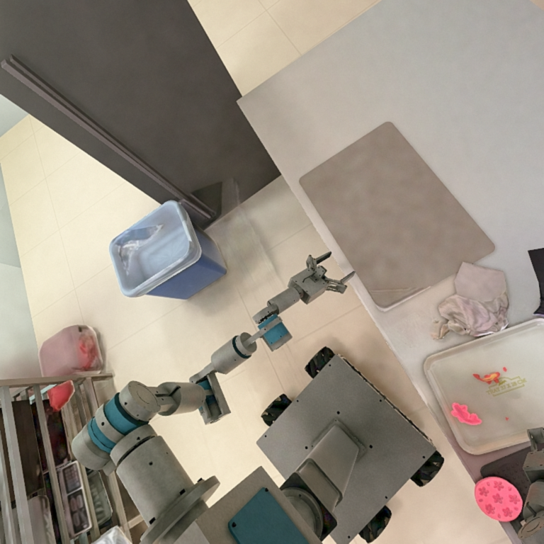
I'd like to know how much farther the blue bin at 180,261 is than the grey-brown mat at 382,178 from where the camera is. Roughly is fine. Spell it out.
Answer:
Two feet.
Estimate how far from the lens the pink flower mould at 507,499 is. Roughly is fine. Spell it out.
Answer:
Three feet.
How far off is the crumpled cloth at 480,285 from whoever took this picture? Roughly is fine. Spell it out.
Answer:
Three feet.
Which would the camera see as farther away: the point at 167,216 or the point at 401,100?
Answer:
The point at 167,216.
